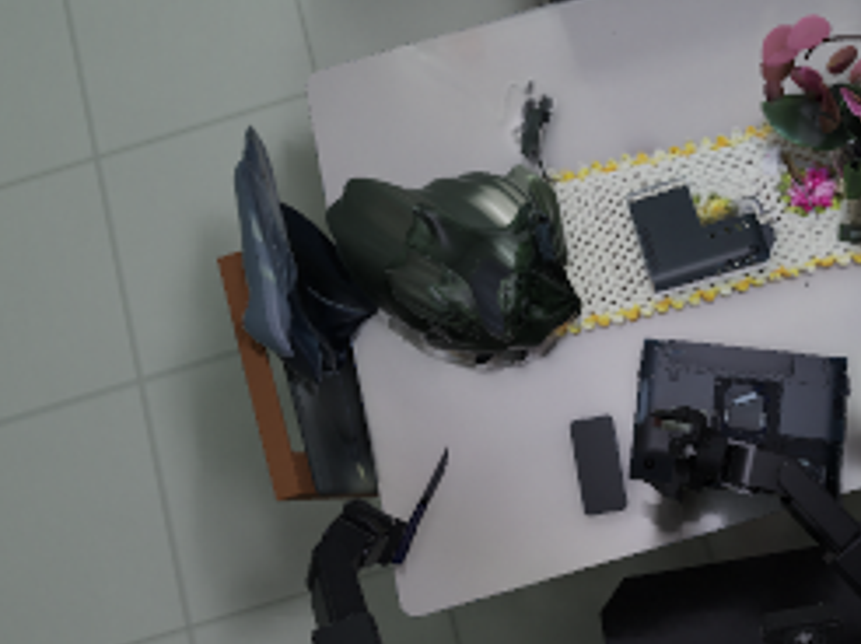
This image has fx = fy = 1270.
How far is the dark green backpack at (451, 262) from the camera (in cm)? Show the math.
Real size ≈ 36.5 cm
Edge pixels: (367, 299), (559, 217)
Size in the image = √((559 - 367)² + (299 - 217)²) = 209 px
Distance from the camera = focal length · real size / size in the image = 1270 · 36.5 / 209 = 221.8 cm
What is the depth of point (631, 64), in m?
2.344
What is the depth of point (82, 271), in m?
3.183
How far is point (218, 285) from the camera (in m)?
3.137
